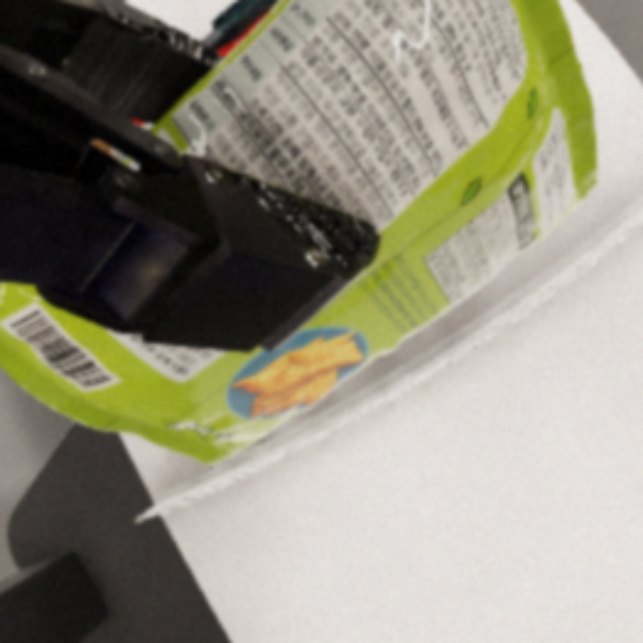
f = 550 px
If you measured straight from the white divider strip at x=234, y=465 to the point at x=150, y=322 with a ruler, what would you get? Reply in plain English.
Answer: Just about 40.6cm.
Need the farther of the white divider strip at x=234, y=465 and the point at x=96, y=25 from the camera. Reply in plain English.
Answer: Farther: the white divider strip at x=234, y=465
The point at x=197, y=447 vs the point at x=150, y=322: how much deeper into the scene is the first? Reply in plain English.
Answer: Something like 16.3cm.
